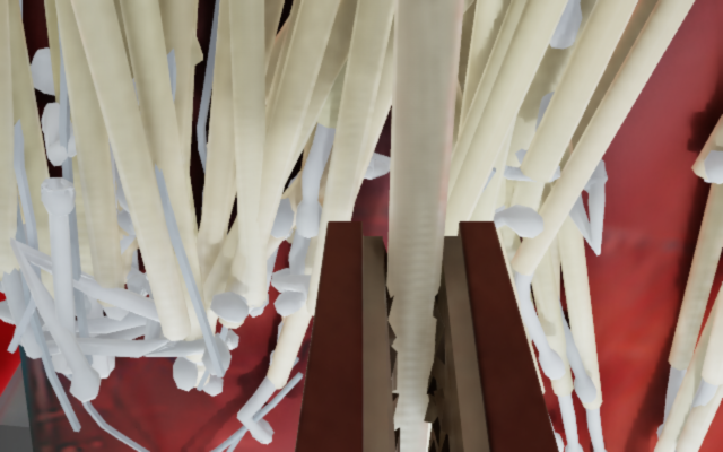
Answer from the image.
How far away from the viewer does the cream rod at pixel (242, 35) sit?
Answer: Approx. 11.7cm
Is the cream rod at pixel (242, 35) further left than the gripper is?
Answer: Yes
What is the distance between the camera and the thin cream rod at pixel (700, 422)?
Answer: Approx. 19.3cm
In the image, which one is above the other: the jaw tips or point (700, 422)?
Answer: The jaw tips
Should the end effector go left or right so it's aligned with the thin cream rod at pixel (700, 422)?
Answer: Right
